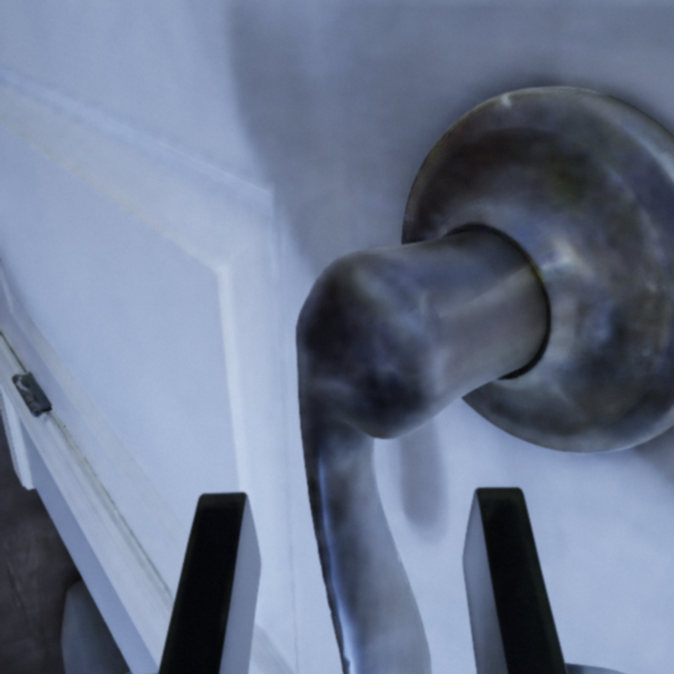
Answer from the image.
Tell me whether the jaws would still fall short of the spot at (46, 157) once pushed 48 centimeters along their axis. no
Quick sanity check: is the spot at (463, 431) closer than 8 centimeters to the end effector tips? yes
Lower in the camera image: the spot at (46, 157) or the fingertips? The fingertips are lower in the camera image.
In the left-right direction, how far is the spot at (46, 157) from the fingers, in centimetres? Probably 18.9 centimeters left.
